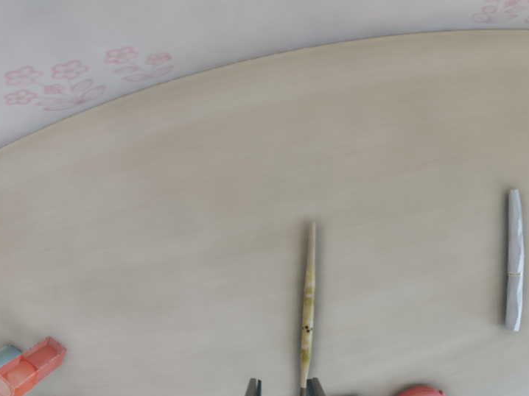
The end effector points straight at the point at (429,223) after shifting 10.8 cm right and 10.2 cm up.
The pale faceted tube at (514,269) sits 22.6 cm from the camera.
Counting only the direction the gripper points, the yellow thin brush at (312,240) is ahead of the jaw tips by 4.2 cm.
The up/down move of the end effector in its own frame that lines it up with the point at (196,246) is 8.6 cm up.
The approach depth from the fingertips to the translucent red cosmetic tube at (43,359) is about 2.5 cm.
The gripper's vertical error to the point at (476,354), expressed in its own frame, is 1.1 cm down.
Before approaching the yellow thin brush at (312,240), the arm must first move 2.0 cm right and 9.1 cm up.
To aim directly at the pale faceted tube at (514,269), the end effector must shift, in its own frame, up.
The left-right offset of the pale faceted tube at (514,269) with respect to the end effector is 18.6 cm right.
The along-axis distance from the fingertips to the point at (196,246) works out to 4.9 cm.
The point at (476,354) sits 17.7 cm from the gripper's fingertips.
